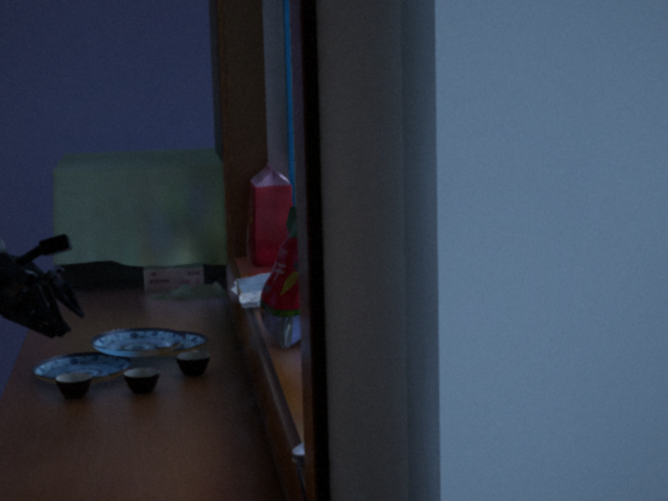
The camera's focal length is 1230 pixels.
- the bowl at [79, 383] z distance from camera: 2.05 metres
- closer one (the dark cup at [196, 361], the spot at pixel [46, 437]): the spot at pixel [46, 437]
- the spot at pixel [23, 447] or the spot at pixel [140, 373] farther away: the spot at pixel [140, 373]
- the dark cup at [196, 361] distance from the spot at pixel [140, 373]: 0.10 metres
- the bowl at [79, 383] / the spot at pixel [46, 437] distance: 0.19 metres
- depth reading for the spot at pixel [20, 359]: 2.33 metres
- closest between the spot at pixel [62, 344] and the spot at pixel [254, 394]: the spot at pixel [254, 394]
